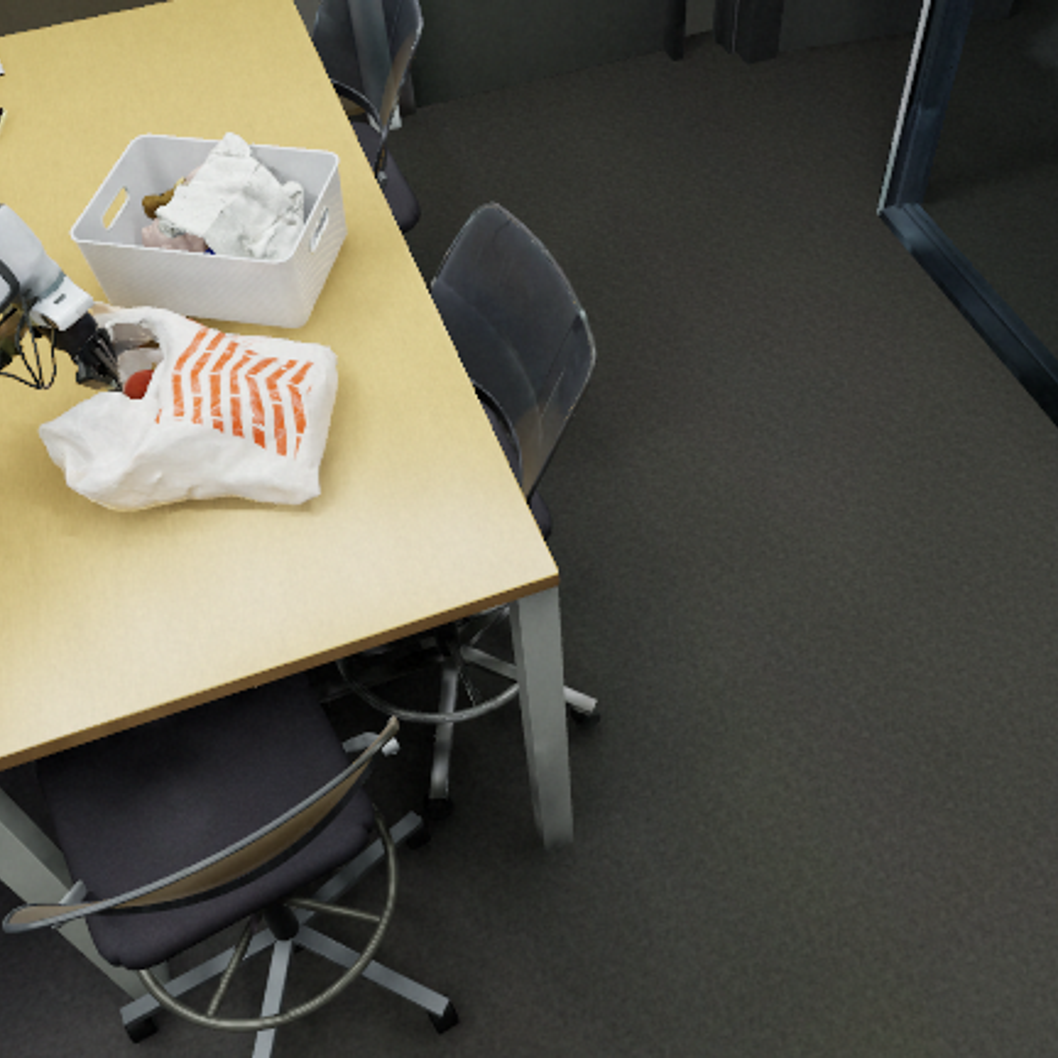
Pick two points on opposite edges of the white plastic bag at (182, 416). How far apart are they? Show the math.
Real size ≈ 36.0 cm
Endpoints: (86, 401), (325, 440)
Size in pixels = sqrt((325 - 86)^2 + (440 - 401)^2) = 242 px
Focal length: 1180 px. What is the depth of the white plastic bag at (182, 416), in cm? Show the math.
Distance from the camera = focal length * real size / size in pixels = 1180 * 36.0 / 242 = 175.5 cm
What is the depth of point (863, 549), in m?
2.95
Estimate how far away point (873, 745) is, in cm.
262.3
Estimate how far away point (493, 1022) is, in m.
2.28
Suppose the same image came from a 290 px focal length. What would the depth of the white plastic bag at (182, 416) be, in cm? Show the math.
Distance from the camera = focal length * real size / size in pixels = 290 * 36.0 / 242 = 43.1 cm
